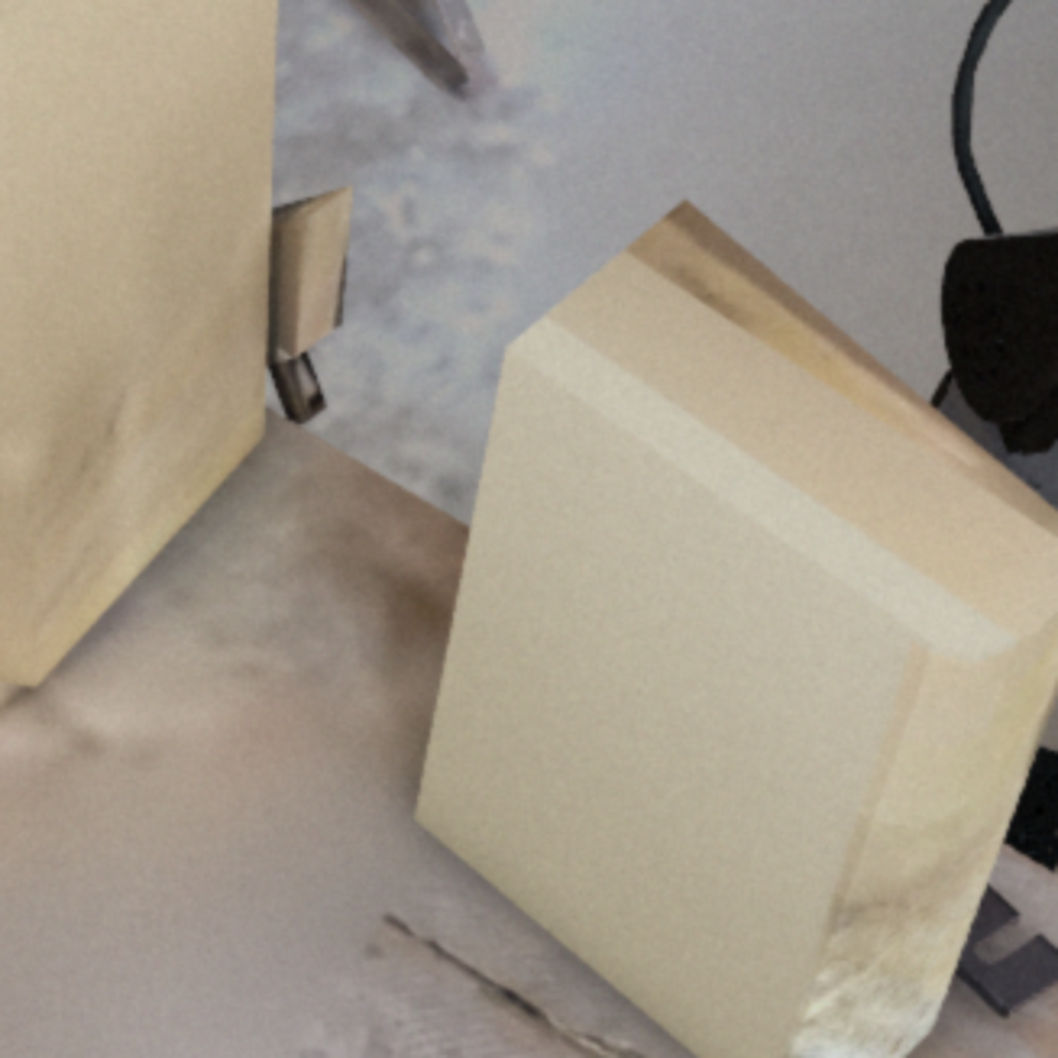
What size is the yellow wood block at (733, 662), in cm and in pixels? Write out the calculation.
Actual size ≈ 16.9 cm
Edges: (485, 455), (989, 877)
Apparent size = √((989 - 485)² + (877 - 455)²) = 657 px
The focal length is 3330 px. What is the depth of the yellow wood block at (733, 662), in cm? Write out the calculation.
Distance = focal length · actual size / apparent size = 3330 · 16.9 / 657 = 85.7 cm
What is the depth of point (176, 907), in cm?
96.5
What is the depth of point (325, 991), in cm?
94.5
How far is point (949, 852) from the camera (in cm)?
83.3
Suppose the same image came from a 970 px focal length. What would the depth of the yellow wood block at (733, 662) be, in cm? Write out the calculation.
Distance = focal length · actual size / apparent size = 970 · 16.9 / 657 = 25.0 cm
